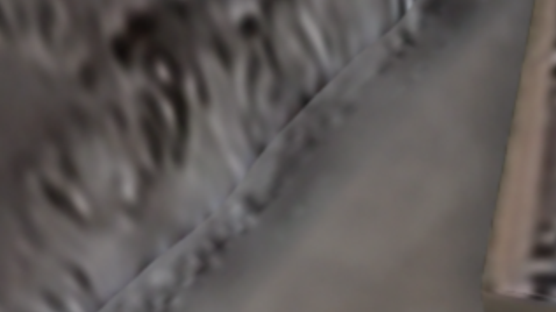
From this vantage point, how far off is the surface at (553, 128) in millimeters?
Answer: About 330mm
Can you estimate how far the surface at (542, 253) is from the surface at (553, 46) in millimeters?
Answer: About 56mm
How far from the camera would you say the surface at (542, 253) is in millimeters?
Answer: About 315mm
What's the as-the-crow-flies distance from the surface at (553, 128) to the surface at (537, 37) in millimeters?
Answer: About 26mm
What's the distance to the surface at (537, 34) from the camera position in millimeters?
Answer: About 344mm
